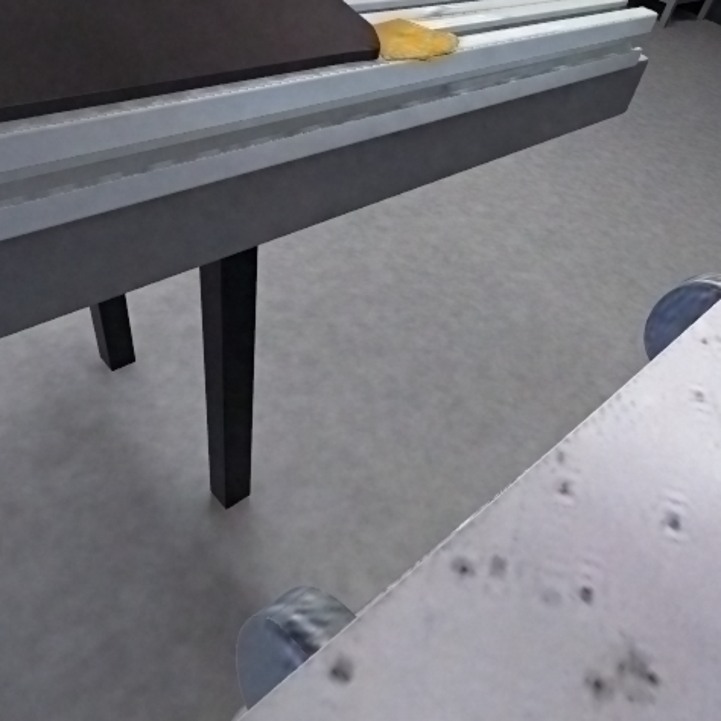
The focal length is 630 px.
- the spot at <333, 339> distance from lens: 0.989 m
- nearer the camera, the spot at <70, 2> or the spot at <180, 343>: the spot at <70, 2>
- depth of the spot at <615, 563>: 0.096 m
